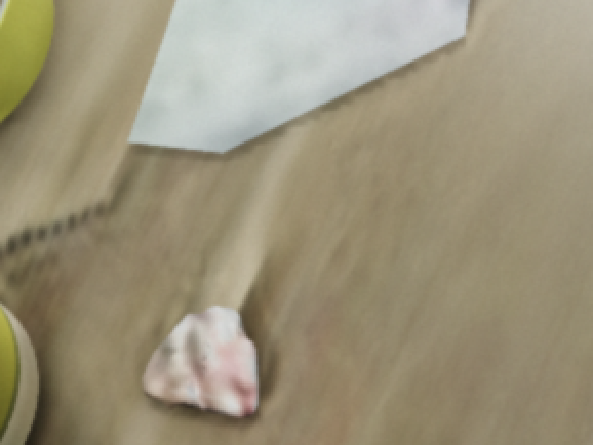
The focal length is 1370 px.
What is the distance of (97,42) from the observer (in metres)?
0.422

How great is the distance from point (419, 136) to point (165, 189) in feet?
0.244

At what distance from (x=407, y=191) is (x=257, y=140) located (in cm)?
4.8

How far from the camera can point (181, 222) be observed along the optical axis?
0.385 m

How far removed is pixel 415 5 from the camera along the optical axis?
1.265 ft

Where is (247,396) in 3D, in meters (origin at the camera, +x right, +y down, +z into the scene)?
(-0.013, 0.045, 0.350)

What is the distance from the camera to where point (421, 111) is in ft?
1.228

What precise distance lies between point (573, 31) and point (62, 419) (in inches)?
6.75

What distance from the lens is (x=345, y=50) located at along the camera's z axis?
0.387 m

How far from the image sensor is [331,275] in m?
0.363

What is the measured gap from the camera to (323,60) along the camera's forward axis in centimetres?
38.8

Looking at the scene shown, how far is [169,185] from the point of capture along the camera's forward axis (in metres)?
0.392

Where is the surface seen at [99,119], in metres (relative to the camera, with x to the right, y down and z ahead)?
(-0.059, -0.031, 0.410)
